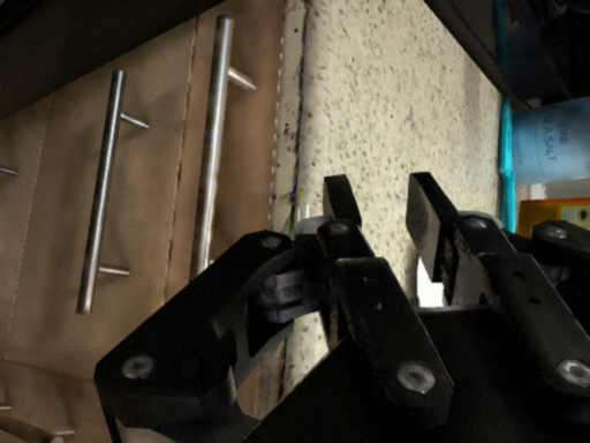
<question>Between point (527, 192) and the turquoise knife located at (505, 215), what's closest to the camera?
1: the turquoise knife located at (505, 215) 2: point (527, 192)</question>
<answer>1</answer>
<question>Between point (314, 288) and point (553, 66), what's closest to the camera?
1: point (553, 66) 2: point (314, 288)</question>
<answer>2</answer>
<question>Between point (287, 380) and point (405, 114), what's closest to the camera?
1: point (405, 114) 2: point (287, 380)</question>
<answer>2</answer>
<question>Distance from point (527, 192) to point (405, 114)?
1: 55.6 centimetres 2: 30.7 centimetres</question>
<answer>2</answer>
<question>Camera distance of point (456, 438)?
1: 7.3 centimetres 2: 12.9 centimetres</question>
<answer>1</answer>
<question>Estimate the distance between the camera and point (445, 352).
1: 4.7 centimetres 2: 9.0 centimetres</question>
<answer>2</answer>
